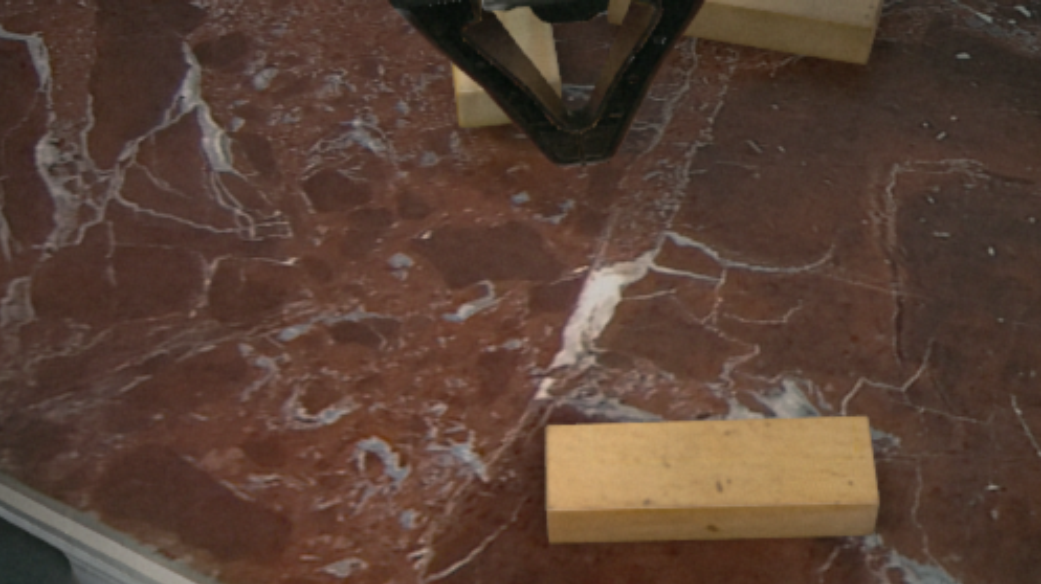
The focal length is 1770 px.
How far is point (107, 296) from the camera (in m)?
0.467
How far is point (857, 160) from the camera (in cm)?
47.4
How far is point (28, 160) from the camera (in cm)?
49.9
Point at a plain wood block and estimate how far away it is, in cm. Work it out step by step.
Location: (623, 490)
Edges: (547, 483), (875, 475)
Size in pixels = √((875 − 547)² + (483 − 475)²) = 328 px
True size ≈ 7.4 cm
Depth = focal length × true size / size in pixels = 1770 × 7.4 / 328 = 39.9 cm
